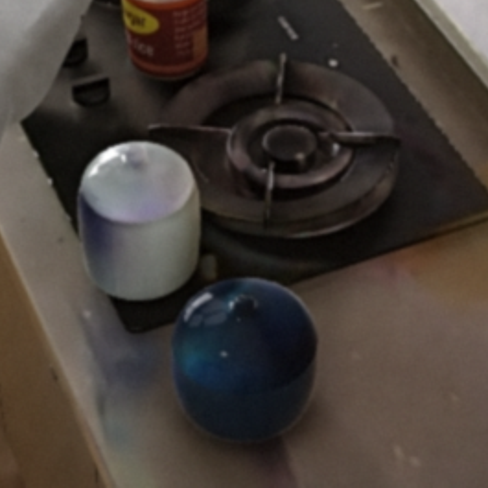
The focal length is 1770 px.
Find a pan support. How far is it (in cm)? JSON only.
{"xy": [253, 81], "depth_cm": 190.9}
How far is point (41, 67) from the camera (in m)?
1.599
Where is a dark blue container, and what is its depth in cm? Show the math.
Pixel: (240, 428)
Edge pixels: (176, 397), (312, 392)
Size in pixels = √((312 − 176)² + (397 − 392)²) = 136 px
Real size ≈ 12.1 cm
Depth = focal length × real size ÷ size in pixels = 1770 × 12.1 ÷ 136 = 157.5 cm
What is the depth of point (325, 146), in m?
1.872
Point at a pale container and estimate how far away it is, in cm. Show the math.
Pixel: (118, 247)
Edge pixels: (81, 246), (200, 237)
Size in pixels = √((200 − 81)² + (246 − 237)²) = 119 px
Real size ≈ 11.3 cm
Depth = focal length × real size ÷ size in pixels = 1770 × 11.3 ÷ 119 = 168.1 cm
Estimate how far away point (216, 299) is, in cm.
156.9
